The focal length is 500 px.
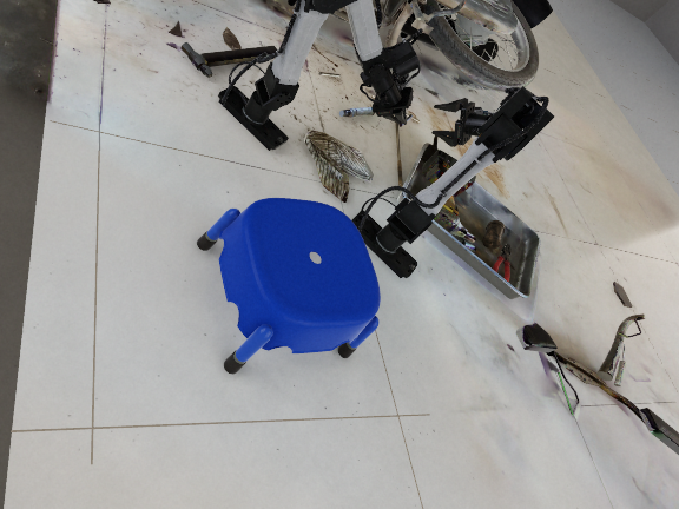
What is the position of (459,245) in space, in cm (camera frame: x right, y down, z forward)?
(32.6, -2.4, 141.3)

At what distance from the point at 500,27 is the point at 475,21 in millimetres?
98

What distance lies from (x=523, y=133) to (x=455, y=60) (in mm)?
777

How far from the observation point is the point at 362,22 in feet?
3.562

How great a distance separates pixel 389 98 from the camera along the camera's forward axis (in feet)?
4.303

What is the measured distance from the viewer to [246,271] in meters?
0.830

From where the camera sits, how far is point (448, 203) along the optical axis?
1469 mm

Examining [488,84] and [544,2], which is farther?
[544,2]

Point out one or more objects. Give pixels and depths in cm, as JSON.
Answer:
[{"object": "striped cloth rag", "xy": [325, 158], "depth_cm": 133.6}]

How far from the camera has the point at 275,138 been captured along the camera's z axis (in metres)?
1.257

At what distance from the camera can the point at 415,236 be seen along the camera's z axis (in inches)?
47.66

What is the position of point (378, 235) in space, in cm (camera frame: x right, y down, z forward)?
(9.6, -4.8, 125.2)

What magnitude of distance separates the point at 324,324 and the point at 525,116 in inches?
24.89

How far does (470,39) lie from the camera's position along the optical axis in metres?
1.750

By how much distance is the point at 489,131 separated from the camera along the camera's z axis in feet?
3.495

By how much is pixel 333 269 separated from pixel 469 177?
0.408 metres

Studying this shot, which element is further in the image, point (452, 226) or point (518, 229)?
point (518, 229)

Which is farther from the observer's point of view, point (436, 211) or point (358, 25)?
point (436, 211)
